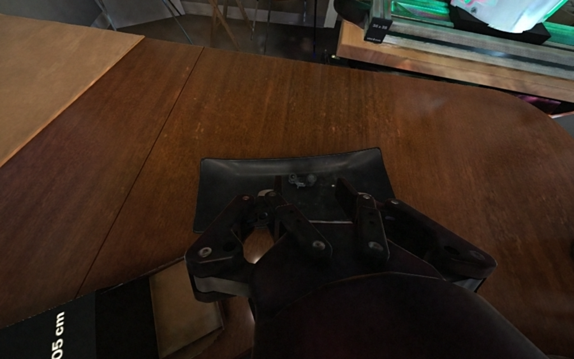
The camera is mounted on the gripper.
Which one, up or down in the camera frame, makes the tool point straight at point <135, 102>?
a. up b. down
a.
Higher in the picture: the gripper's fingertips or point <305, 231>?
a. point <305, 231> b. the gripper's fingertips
b.
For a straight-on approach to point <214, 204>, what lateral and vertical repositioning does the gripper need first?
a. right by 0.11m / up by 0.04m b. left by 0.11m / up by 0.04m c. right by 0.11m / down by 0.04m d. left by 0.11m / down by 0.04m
d.
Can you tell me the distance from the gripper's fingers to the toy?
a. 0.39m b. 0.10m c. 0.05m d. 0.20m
c.
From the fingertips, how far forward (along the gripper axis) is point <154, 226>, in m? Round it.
0.03m
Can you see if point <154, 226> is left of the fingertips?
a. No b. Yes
b.
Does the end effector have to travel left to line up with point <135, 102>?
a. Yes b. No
a.
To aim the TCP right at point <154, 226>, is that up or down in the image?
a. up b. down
b.
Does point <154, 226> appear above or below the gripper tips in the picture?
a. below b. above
a.
